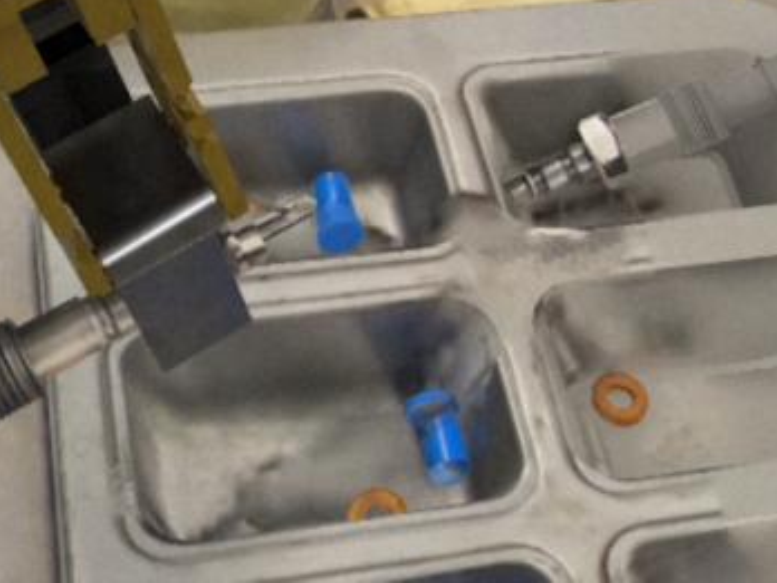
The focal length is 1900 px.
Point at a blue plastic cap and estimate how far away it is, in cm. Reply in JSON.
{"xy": [445, 470], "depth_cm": 49.3}
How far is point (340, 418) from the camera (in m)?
0.51
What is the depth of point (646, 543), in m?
0.46
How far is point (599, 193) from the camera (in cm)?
57.8
